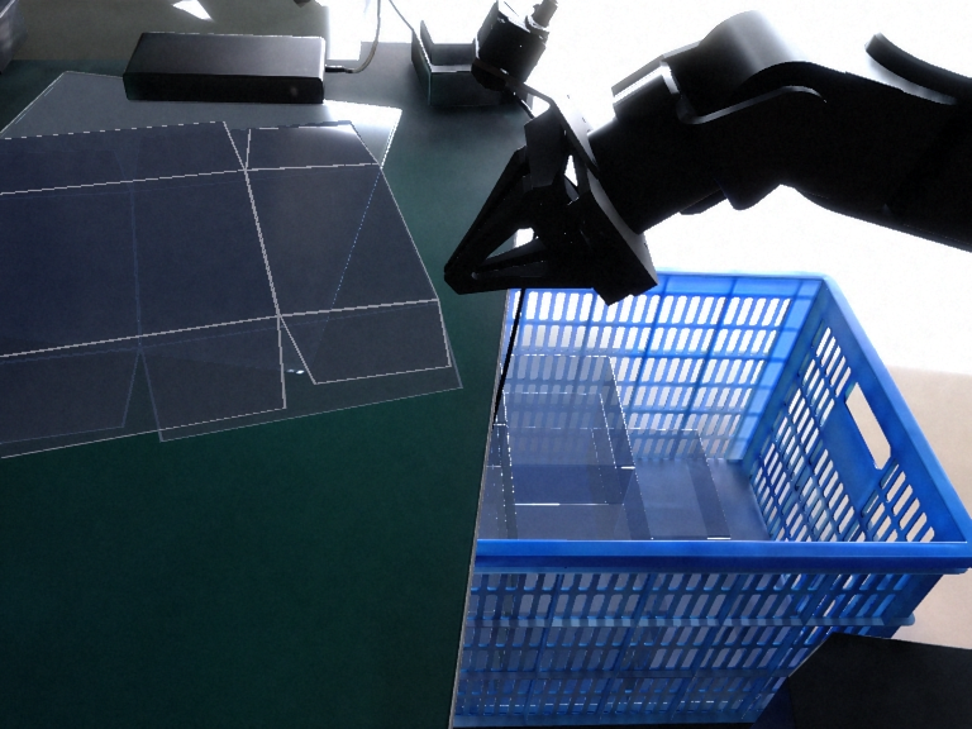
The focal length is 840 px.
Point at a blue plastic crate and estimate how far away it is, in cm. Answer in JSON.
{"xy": [924, 563], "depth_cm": 83.7}
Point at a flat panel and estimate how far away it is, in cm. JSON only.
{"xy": [129, 317], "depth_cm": 46.8}
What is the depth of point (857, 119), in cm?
36.8
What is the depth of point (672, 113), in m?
0.378
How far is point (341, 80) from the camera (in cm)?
72.3
